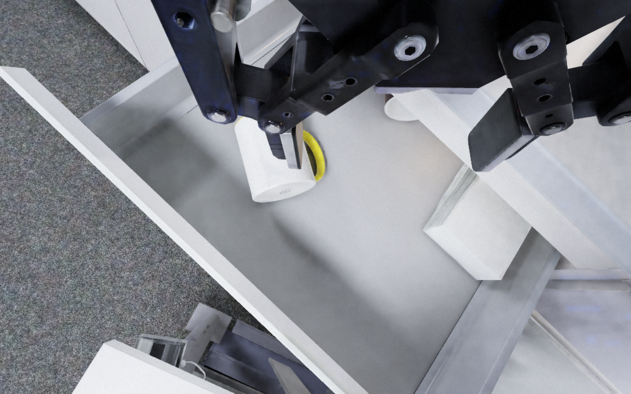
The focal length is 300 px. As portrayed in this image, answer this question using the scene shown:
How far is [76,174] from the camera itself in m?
1.007

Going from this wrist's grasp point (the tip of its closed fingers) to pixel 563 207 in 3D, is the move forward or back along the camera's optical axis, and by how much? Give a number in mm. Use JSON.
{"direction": "forward", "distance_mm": 147}

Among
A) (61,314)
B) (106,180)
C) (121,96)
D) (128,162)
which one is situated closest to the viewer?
(121,96)

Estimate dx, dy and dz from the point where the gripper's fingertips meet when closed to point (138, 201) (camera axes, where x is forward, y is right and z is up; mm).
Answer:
(87, -184, -22)

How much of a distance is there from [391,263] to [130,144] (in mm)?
385

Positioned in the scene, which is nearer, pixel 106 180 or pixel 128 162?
pixel 128 162

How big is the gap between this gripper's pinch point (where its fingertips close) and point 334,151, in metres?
0.293

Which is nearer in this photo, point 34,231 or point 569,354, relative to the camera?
point 569,354

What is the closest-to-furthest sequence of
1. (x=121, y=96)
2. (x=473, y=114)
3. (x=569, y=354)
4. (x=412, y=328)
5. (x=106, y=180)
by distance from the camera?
(x=473, y=114) < (x=121, y=96) < (x=412, y=328) < (x=569, y=354) < (x=106, y=180)

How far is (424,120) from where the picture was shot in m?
0.390

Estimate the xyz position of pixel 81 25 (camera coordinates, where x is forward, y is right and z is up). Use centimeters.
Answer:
(113.9, -88.0, 64.6)

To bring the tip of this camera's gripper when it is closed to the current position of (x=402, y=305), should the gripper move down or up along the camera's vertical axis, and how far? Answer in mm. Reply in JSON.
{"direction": "down", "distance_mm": 168}

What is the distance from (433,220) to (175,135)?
15.08 inches

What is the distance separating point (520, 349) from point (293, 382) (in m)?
0.495

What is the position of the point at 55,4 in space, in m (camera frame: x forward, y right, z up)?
(1.137, -0.976, 0.724)

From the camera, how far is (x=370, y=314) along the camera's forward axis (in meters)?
0.405

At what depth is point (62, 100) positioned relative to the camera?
105.6cm

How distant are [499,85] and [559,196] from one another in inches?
5.06

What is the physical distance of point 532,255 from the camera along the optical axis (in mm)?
437

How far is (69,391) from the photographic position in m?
0.862

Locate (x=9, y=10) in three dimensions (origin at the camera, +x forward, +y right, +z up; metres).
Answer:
(1.093, -1.106, 0.676)

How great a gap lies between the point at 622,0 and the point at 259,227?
1.230 feet

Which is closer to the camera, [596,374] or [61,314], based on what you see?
[596,374]

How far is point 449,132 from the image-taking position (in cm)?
37.5

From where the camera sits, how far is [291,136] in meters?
0.120

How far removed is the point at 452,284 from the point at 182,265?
2.837ft

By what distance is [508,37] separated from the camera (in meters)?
0.063
